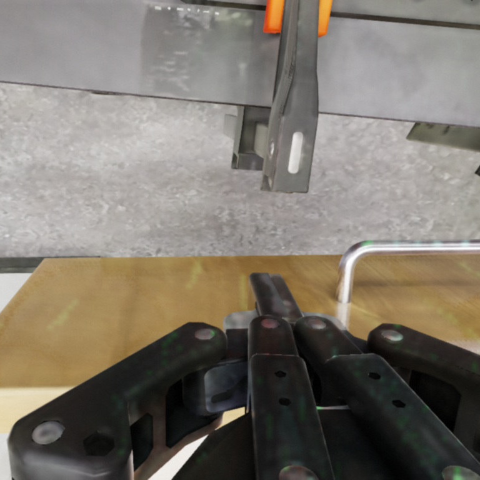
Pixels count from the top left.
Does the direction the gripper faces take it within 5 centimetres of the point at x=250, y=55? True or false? False
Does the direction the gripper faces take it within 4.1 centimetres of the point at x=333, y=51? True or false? False
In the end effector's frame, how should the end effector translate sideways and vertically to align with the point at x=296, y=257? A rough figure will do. Right by 5 centimetres / down by 3 centimetres
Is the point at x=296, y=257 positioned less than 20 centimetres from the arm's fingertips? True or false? True
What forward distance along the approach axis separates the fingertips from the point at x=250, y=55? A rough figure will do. 9 centimetres
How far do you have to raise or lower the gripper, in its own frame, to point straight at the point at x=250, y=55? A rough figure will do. Up by 9 centimetres
